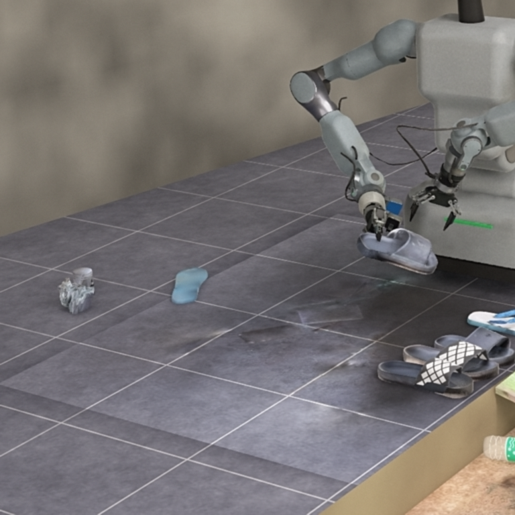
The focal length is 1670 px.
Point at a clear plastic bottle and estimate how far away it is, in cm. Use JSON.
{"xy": [508, 445], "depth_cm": 422.8}
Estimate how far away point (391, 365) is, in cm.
440.4
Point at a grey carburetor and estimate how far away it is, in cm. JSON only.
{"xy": [69, 298], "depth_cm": 490.2}
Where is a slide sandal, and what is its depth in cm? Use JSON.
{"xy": [436, 370], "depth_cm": 424.3}
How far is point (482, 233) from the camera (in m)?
4.845
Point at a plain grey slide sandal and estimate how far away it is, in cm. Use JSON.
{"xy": [392, 251], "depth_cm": 463.7}
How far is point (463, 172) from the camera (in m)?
4.482
